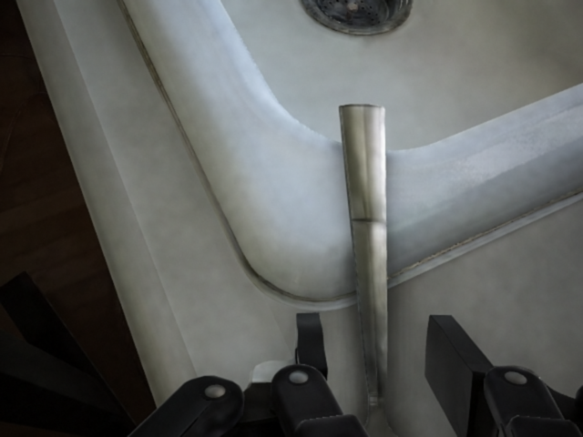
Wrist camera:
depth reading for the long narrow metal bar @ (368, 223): 21.1 centimetres
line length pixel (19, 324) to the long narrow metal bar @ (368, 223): 100.6 centimetres
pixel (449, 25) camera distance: 52.9 centimetres
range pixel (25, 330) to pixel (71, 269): 17.4 centimetres
